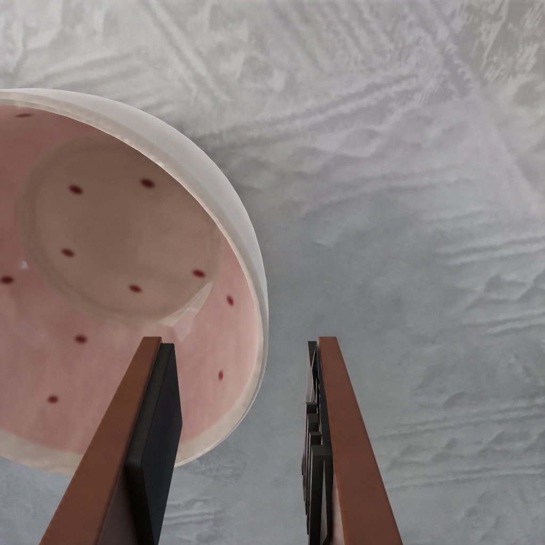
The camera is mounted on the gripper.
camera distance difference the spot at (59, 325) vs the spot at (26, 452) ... 0.030 meters
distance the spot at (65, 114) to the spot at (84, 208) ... 0.078 meters
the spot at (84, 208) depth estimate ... 0.191 meters
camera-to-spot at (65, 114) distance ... 0.118 meters
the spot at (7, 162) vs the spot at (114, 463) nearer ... The spot at (114, 463)
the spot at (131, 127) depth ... 0.123 meters
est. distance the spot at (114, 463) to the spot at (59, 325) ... 0.128 meters
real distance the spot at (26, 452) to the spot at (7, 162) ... 0.094 meters
